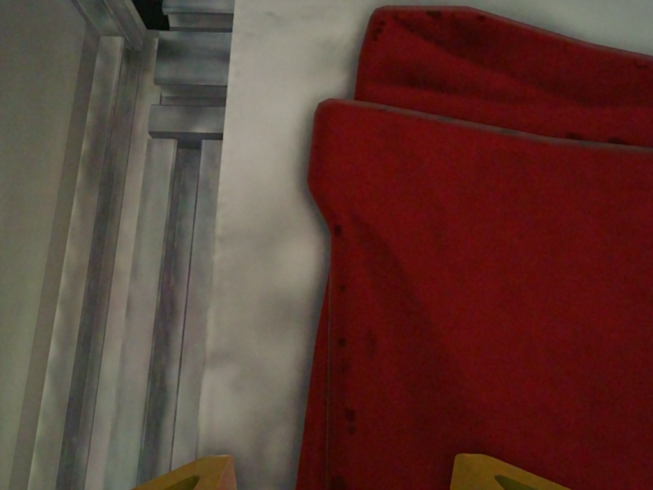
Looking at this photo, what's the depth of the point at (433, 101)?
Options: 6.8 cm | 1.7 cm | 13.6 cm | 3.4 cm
13.6 cm
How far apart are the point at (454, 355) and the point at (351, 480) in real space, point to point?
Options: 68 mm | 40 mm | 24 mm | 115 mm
40 mm
